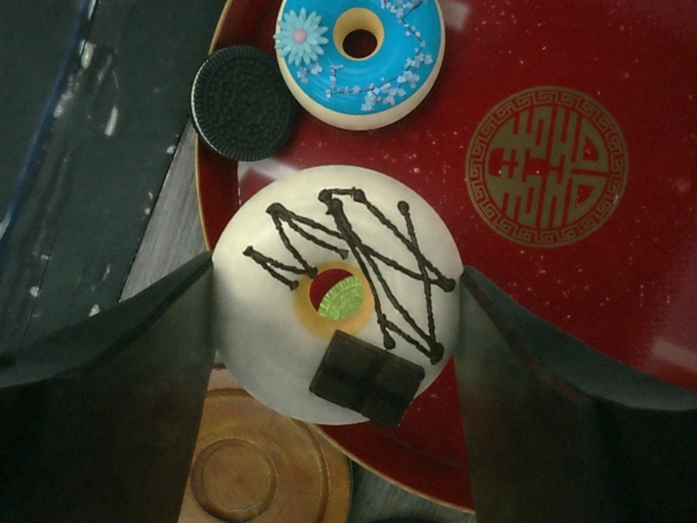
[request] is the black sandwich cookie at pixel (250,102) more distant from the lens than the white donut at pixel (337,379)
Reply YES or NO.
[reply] YES.
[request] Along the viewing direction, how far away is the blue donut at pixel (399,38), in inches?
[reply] 8.2
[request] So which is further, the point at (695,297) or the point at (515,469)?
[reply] point at (695,297)
